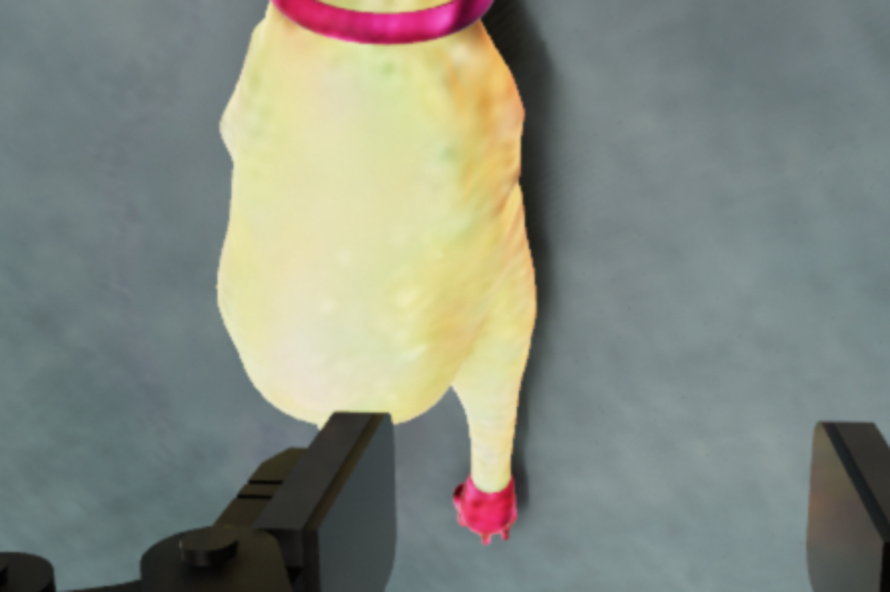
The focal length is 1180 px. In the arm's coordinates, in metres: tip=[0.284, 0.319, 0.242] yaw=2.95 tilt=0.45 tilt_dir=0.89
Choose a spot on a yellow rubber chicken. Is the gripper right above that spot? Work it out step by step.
Yellow rubber chicken: at (392, 313)
Going straight down, the gripper lands at: (758, 35)
Error right in the image: about -0.069 m
Error up in the image: about -0.049 m
Image right, in the arm's axes = (cos(yaw), sin(yaw)) = (cos(2.95), sin(2.95)) = (-0.982, 0.190)
Image up, in the arm's axes = (-sin(yaw), cos(yaw)) = (-0.190, -0.982)
Move = error right * image right + error up * image up = -0.069 * (-0.982, 0.190) + (-0.049) * (-0.190, -0.982) = (0.077, 0.035) m
New position = tip + move = (0.284, 0.319) + (0.077, 0.035) = (0.361, 0.354) m
Length of the move = sqrt(0.077^2 + 0.035^2) = 0.085 m
Lined up (within 0.02 m)? 0.085 >= 0.02, so no
